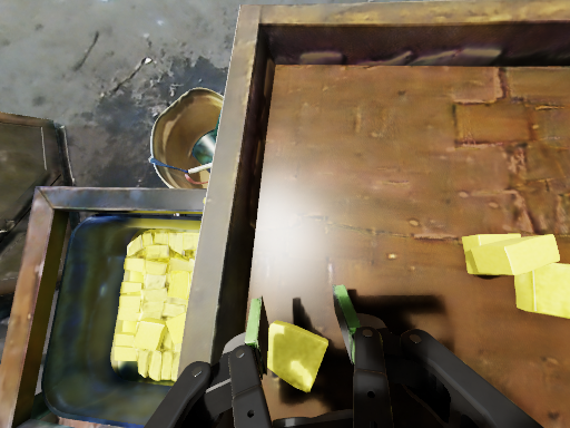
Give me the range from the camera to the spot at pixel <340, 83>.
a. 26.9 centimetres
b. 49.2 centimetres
a. 26.9 centimetres
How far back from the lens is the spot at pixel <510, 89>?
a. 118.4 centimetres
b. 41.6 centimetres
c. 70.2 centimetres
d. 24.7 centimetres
d. 24.7 centimetres
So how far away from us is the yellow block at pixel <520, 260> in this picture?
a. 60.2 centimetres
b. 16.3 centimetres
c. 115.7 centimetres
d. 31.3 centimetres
b. 16.3 centimetres
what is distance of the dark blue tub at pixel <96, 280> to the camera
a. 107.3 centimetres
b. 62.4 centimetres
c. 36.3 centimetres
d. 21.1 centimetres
c. 36.3 centimetres
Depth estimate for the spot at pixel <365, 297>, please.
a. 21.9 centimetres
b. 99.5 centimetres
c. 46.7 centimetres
a. 21.9 centimetres
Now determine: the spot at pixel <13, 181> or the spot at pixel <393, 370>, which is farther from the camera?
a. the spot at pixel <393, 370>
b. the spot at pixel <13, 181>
b. the spot at pixel <13, 181>
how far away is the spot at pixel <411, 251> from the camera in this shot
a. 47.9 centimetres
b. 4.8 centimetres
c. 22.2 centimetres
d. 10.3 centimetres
c. 22.2 centimetres
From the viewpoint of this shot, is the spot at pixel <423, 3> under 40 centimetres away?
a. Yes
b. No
a. Yes
